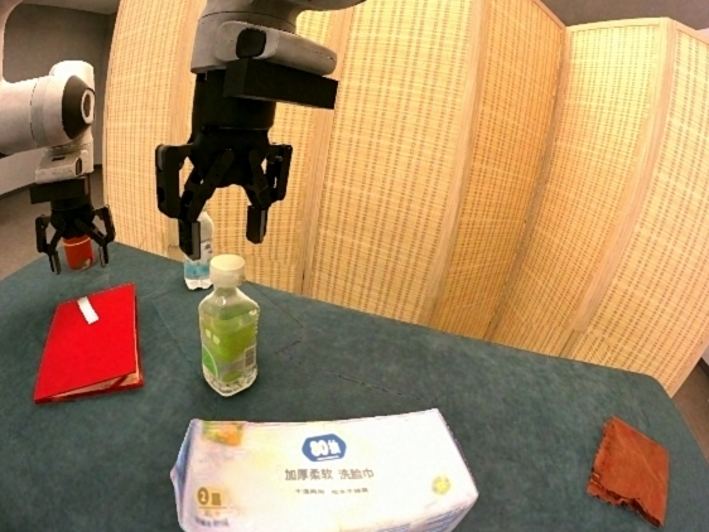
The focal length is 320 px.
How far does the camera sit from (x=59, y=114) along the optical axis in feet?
0.755

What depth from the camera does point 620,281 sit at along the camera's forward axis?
75.7cm

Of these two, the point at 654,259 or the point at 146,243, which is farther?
the point at 146,243

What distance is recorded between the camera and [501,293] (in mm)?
1357

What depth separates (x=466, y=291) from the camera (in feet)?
3.860

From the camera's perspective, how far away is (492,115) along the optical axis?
2.858 feet

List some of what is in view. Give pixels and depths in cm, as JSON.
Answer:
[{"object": "tissue pack", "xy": [242, 504], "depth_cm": 15.0}, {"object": "clear bottle", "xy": [228, 363], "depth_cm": 33.3}, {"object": "red book", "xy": [90, 367], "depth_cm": 29.0}, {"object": "reddish-brown cloth", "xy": [617, 482], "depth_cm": 25.4}]

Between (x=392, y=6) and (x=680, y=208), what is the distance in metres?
1.074

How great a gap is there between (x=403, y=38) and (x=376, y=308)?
37.33 inches

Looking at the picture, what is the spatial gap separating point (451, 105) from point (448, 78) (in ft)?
0.275

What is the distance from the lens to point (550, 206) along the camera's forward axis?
108.9cm

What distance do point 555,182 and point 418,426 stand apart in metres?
1.196

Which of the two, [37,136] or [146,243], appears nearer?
[37,136]

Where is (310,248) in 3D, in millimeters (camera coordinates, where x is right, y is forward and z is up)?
(-167, 1224, 66)

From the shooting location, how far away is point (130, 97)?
33.10 inches

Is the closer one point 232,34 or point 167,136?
point 232,34

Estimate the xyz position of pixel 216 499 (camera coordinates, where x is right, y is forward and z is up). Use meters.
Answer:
(-0.085, 0.148, -0.144)

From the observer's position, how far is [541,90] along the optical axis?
3.083 feet
